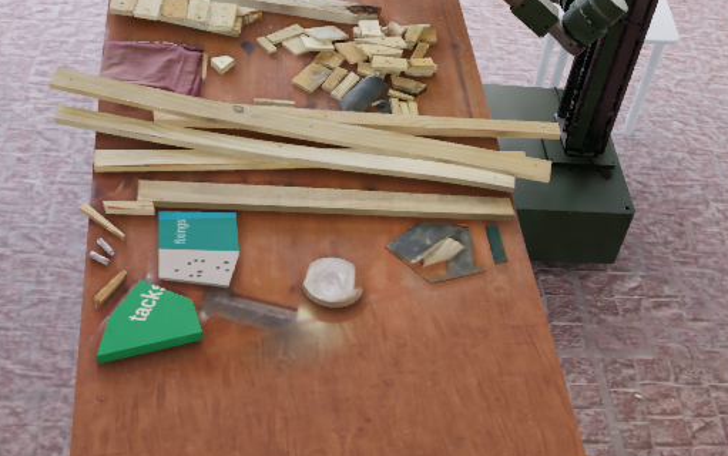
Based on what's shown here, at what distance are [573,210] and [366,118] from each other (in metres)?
0.916

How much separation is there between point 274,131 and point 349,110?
0.569 feet

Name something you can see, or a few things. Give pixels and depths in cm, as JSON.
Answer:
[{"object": "long wooden slat", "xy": [302, 131], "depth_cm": 214.1}, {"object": "green box", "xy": [163, 308], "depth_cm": 181.0}]

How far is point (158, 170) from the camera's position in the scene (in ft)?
6.764

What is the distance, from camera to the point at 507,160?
2165 millimetres

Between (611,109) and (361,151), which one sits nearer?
(361,151)

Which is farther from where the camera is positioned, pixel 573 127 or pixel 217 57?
pixel 573 127

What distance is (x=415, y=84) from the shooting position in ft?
7.626

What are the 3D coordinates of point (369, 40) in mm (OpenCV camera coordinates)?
(13, -383, 2376)

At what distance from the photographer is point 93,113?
210.9 cm

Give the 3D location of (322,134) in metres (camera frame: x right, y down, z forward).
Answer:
(-0.076, -0.173, 2.143)

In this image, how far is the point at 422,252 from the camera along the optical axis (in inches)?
78.52

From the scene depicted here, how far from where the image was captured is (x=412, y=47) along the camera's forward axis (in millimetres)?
2420

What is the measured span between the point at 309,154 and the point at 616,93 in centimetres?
113.7

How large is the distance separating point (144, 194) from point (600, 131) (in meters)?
1.453

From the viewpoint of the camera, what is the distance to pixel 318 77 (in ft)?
7.554

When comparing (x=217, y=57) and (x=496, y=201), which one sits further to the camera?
(x=217, y=57)

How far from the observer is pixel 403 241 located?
2.009m
